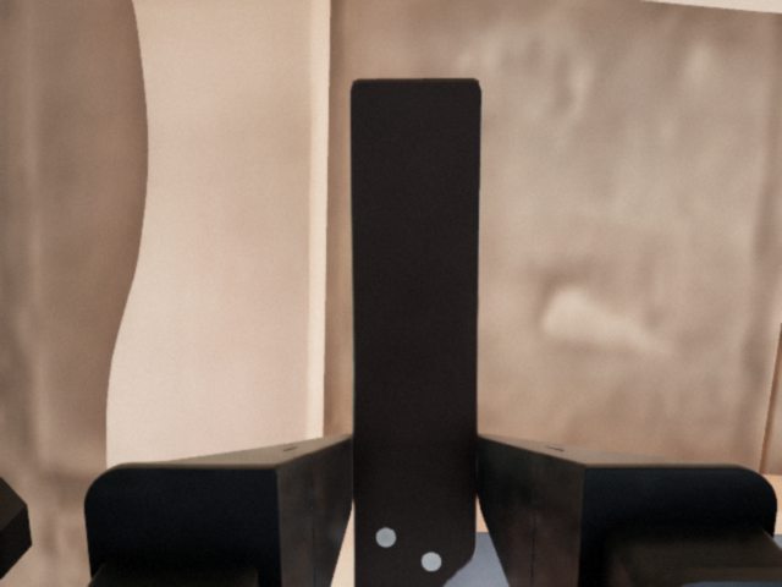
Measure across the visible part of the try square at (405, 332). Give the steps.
Physical size ≈ 3.0 cm
Opposite edges: (351, 333), (478, 332)
Size in the image = √((478 - 351)² + (333 - 332)²) = 127 px
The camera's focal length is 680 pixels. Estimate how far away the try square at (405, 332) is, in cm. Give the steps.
Distance from the camera = focal length × physical size / size in the image = 680 × 3.0 / 127 = 16.1 cm
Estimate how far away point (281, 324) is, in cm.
19.4
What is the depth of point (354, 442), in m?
0.16
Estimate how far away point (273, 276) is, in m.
0.19
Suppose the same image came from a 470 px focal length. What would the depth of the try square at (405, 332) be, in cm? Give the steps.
Distance from the camera = focal length × physical size / size in the image = 470 × 3.0 / 127 = 11.1 cm
